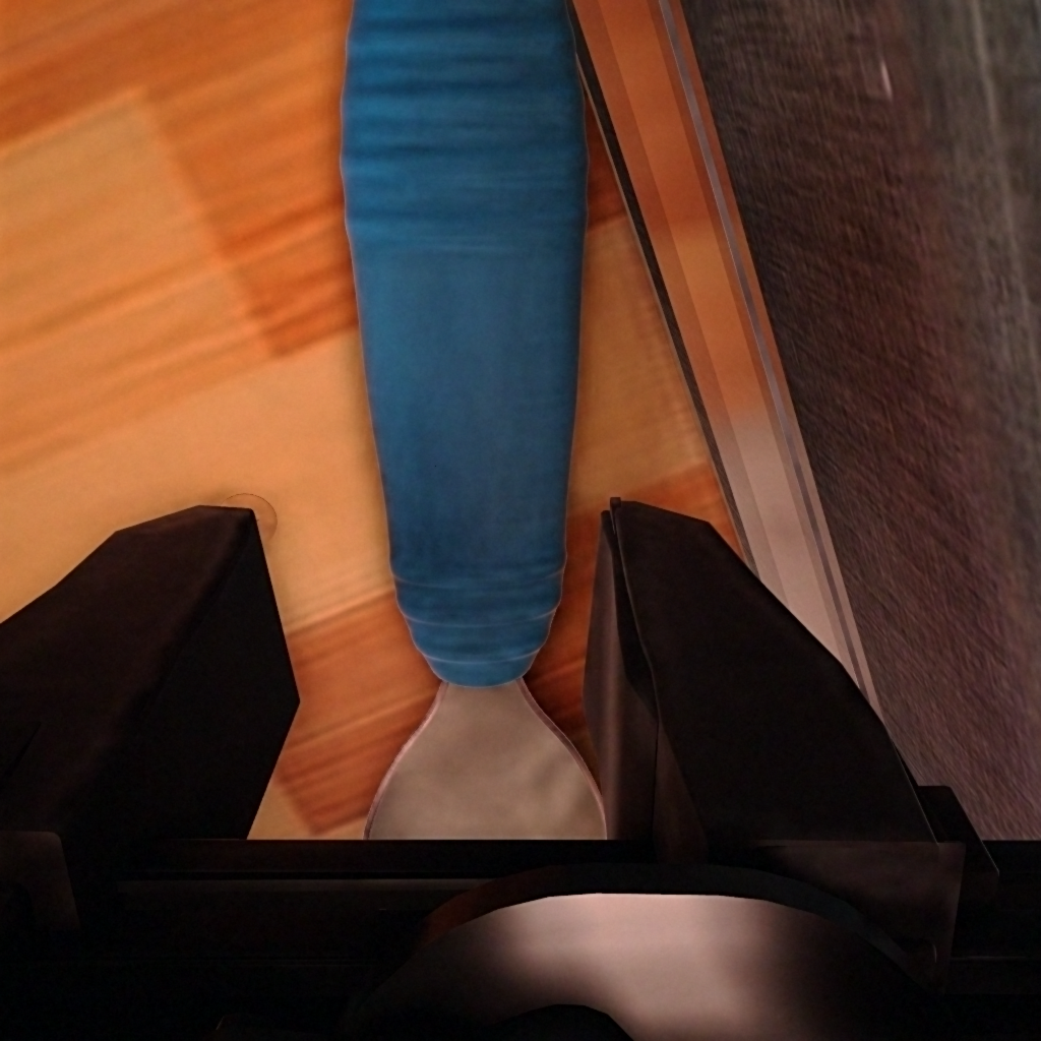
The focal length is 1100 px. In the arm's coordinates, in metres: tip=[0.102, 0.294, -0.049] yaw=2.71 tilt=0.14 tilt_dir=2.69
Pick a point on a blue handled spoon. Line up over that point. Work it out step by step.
Blue handled spoon: at (475, 284)
Where the gripper would land: (431, 568)
Error right in the image ≈ 0.005 m
Error up in the image ≈ 0.031 m
Image right, in the arm's axes = (cos(yaw), sin(yaw)) = (cos(2.71), sin(2.71)) = (-0.908, 0.418)
Image up, in the arm's axes = (-sin(yaw), cos(yaw)) = (-0.418, -0.908)
Move = error right × image right + error up × image up = 0.005 × (-0.908, 0.418) + 0.031 × (-0.418, -0.908) = (-0.017, -0.026) m
New position = tip + move = (0.102, 0.294) + (-0.017, -0.026) = (0.085, 0.268) m
Distance to move = √((-0.017)² + (-0.026)²) = 0.031 m
Lined up already (within 0.02 m)? 0.031 ≥ 0.02, so no
